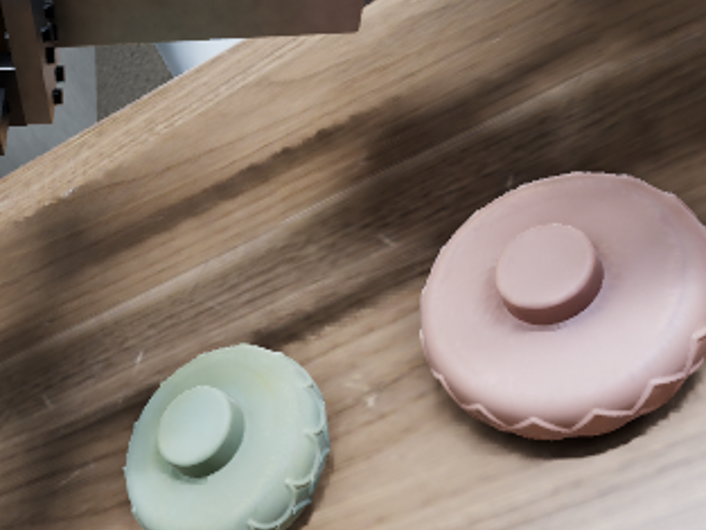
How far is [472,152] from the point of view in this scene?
0.311 m

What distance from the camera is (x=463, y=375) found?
248 mm

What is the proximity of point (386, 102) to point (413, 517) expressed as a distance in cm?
15.1

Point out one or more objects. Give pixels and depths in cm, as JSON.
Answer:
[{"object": "pink stacking ring", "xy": [515, 310], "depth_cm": 24.5}, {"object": "green stacking ring", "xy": [235, 488], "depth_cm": 25.8}]

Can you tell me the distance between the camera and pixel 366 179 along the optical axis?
0.325 meters

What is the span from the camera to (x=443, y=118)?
32.5cm

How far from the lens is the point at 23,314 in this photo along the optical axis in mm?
368

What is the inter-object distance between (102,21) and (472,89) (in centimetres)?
14.1

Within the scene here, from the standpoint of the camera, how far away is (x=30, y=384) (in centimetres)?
34.4

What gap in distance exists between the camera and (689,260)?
23.9 cm

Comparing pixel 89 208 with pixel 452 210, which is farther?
pixel 89 208

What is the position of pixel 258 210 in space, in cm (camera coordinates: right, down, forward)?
(-3.4, -1.9, 34.0)

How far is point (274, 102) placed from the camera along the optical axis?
369 millimetres

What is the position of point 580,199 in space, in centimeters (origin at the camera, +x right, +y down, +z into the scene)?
(5.8, -1.7, 26.2)

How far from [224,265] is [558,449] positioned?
137mm

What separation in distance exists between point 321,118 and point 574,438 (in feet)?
0.517
